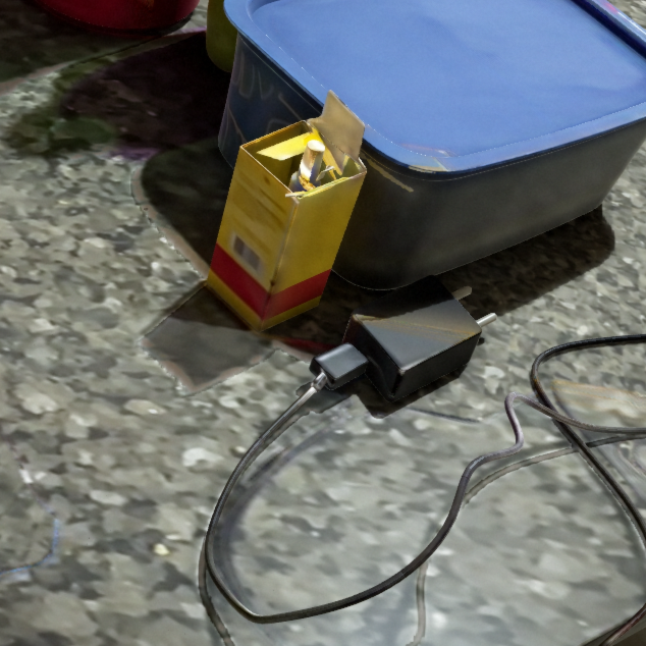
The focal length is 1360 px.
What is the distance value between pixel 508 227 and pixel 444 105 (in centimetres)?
7.4

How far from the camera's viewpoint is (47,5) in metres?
0.723

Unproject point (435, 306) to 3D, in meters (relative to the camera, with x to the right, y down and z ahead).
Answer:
(0.049, -0.007, 0.597)

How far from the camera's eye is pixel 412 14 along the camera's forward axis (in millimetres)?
660

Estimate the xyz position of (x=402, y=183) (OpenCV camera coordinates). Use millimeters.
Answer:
(34, -59, 577)

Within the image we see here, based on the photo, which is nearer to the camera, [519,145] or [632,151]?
[519,145]

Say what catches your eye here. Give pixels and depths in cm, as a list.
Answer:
- yellow carton (270, 231): 55.5 cm
- blue lidded box (429, 92): 61.4 cm
- black charger (390, 340): 57.5 cm

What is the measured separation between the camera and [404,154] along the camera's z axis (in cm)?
56.4

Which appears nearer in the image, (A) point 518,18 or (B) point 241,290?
(B) point 241,290

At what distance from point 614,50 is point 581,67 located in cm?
3.3

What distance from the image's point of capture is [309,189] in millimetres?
561

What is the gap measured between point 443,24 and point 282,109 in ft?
0.336

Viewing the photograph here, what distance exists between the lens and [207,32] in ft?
2.357

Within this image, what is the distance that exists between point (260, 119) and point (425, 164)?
0.101m

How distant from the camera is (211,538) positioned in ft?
1.647

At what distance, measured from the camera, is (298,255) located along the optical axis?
22.27 inches

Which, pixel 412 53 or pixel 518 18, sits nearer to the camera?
pixel 412 53

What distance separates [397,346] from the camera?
0.573m
